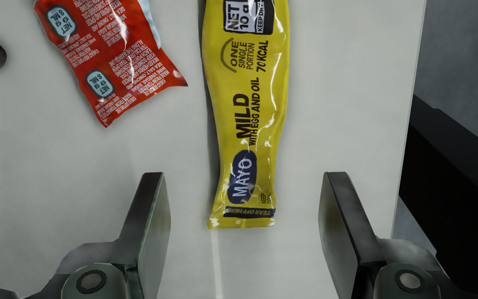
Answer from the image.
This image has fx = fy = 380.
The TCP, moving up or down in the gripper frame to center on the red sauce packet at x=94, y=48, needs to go 3.8 centimeters up.
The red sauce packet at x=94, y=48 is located 7.0 centimeters from the end effector's fingertips.
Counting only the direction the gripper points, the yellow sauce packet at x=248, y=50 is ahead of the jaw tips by 3.2 centimeters.
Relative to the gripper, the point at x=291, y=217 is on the right.
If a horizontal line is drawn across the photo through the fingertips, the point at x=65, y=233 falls below it.
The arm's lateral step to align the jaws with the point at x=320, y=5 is 2.5 centimeters to the right.
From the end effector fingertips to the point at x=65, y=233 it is 9.9 centimeters.
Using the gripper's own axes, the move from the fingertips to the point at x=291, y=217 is 2.1 centimeters to the right, 3.8 centimeters down and 3.2 centimeters forward.
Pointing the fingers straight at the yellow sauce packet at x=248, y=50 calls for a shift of 0.1 centimeters to the right and 3.6 centimeters up.
